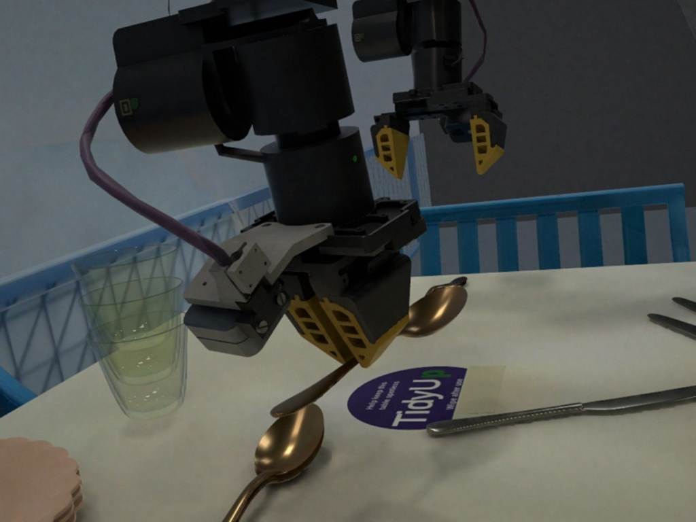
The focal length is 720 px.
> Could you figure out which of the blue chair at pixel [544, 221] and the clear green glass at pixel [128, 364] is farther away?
the blue chair
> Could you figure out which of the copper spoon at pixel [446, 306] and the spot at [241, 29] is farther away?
the copper spoon at pixel [446, 306]
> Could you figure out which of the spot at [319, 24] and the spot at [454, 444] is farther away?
the spot at [454, 444]
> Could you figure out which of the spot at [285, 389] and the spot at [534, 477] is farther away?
the spot at [285, 389]
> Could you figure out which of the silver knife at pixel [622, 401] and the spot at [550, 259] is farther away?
the spot at [550, 259]
